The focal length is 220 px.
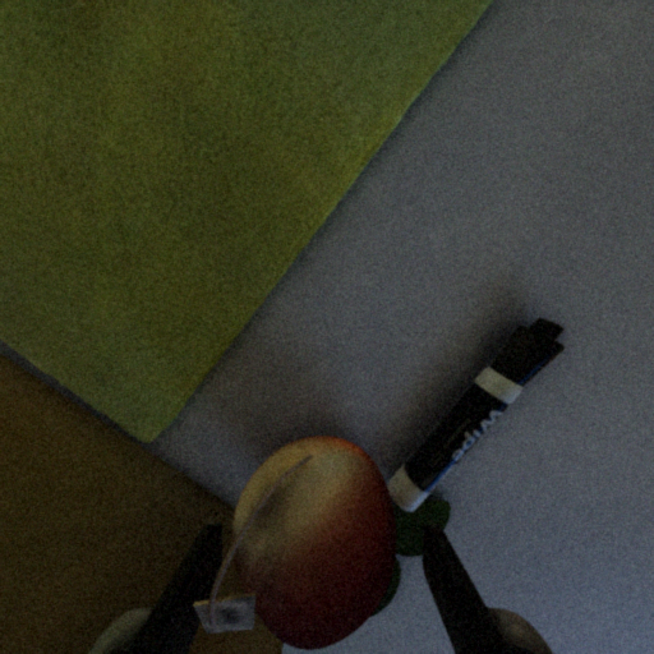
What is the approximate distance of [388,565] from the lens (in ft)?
0.299

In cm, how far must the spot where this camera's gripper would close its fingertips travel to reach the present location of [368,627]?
17.5

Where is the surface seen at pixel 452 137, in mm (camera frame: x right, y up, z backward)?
(53, 80, -95)

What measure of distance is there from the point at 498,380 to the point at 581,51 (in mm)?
132

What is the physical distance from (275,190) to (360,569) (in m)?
0.154

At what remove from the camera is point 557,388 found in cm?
12.1

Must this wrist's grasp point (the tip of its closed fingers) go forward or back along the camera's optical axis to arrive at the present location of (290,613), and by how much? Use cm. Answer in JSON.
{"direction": "back", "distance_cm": 3.1}

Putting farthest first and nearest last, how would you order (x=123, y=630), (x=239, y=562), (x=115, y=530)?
(x=115, y=530), (x=239, y=562), (x=123, y=630)

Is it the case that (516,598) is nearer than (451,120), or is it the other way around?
(451,120)

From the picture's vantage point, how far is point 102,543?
0.108 m

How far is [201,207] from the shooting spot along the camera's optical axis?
104 mm

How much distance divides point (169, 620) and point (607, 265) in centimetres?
21.1

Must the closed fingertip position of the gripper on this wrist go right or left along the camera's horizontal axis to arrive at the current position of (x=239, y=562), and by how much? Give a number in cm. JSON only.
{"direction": "left", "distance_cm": 3.2}

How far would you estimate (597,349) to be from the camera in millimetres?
114

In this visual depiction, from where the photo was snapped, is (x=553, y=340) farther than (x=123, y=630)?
Yes

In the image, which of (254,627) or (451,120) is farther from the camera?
(254,627)

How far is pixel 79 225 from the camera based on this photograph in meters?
0.110

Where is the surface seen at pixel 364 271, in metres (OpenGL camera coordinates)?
(0.019, 0.027, -0.111)

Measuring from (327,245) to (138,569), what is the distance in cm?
18.3

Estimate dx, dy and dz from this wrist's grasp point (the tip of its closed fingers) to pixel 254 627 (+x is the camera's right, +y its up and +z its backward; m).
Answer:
(-0.037, -0.072, -0.014)

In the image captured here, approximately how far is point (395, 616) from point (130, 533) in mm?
207

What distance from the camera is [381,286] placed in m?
0.113

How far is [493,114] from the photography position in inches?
3.62

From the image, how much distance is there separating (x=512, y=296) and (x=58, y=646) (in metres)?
0.235

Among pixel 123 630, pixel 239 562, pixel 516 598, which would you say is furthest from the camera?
pixel 516 598

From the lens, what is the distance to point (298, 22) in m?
0.085

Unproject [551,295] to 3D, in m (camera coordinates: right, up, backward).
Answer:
(0.108, 0.015, -0.109)
